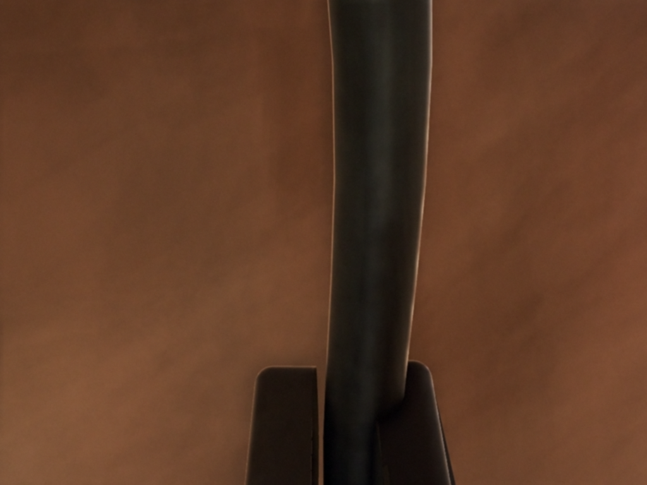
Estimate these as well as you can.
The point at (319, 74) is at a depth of 0.105 m.
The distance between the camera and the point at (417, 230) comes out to 0.068 m.
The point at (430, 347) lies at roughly 0.145 m from the camera.
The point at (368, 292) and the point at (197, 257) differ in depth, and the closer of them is the point at (368, 292).
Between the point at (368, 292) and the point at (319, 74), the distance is 0.046 m.
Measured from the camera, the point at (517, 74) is 0.127 m away.
